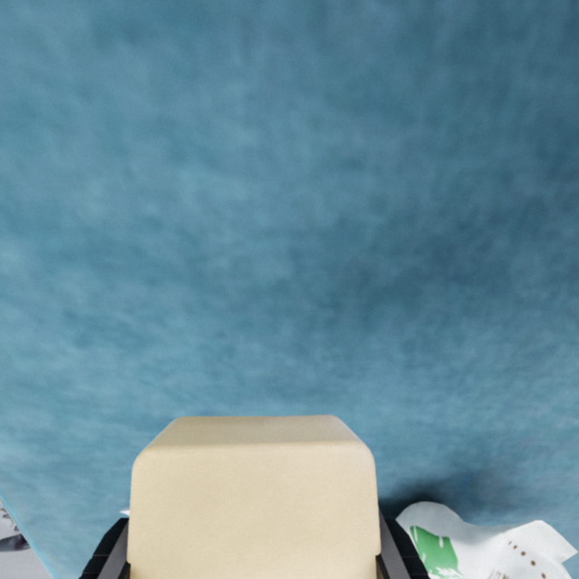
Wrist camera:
What is the distance between the camera and the white snack bag at pixel (469, 561) (millimeters)?
182 millimeters.
Tell me which of pixel (278, 205) and pixel (274, 552) is more distant from the lens.
Pixel (278, 205).
camera distance: pixel (534, 432) less than pixel (365, 95)? Write 1 for yes and 0 for no.
0
How far does pixel (105, 467) lie from the point of view of this shot (millimeters)?
217 millimeters.
Straight-line distance, the white snack bag at pixel (469, 561) to pixel (534, 432) (millimeters)?
103 millimeters.
